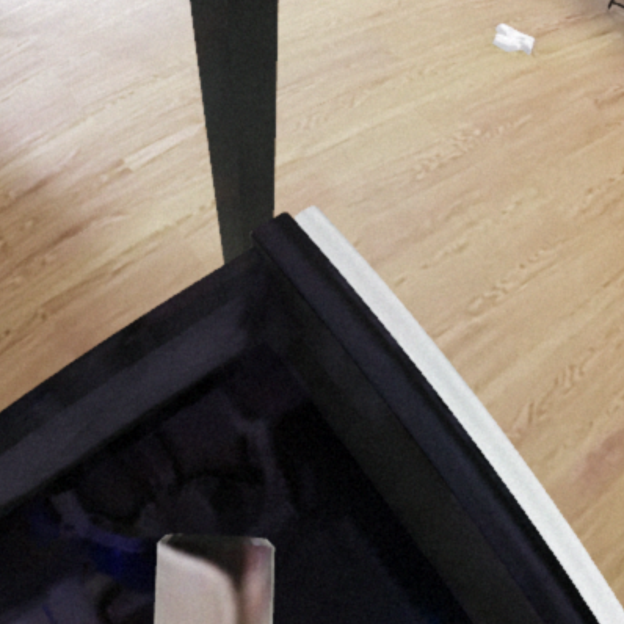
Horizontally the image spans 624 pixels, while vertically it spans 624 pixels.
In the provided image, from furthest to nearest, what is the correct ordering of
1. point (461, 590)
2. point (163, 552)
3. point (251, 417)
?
point (251, 417), point (461, 590), point (163, 552)

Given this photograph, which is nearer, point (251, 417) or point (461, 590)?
point (461, 590)

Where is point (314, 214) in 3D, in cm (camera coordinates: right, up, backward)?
(0.1, 2.3, -13.2)

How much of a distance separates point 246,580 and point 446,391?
2.26 inches

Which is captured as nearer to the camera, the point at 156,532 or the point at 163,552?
the point at 163,552

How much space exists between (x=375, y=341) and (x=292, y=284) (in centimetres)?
2.2

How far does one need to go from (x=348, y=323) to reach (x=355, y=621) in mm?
87

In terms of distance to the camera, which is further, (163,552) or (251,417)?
(251,417)

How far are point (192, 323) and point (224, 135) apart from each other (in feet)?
1.133

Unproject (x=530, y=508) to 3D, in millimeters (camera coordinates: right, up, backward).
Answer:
(47, -40, -107)

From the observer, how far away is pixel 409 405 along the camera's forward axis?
0.375 ft

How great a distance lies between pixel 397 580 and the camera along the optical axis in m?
0.147

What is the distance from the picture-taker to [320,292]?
4.87 inches

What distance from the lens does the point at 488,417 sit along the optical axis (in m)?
0.114

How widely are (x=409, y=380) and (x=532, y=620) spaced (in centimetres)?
6.0

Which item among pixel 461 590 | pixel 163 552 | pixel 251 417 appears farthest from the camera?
pixel 251 417

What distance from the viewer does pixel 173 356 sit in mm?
140

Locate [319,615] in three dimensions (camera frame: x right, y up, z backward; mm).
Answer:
(3, -85, -142)

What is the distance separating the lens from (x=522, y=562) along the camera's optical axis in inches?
4.01

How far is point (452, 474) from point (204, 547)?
52 millimetres

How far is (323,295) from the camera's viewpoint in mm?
123

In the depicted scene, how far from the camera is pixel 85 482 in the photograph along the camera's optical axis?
0.500 feet

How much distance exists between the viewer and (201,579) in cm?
8.3
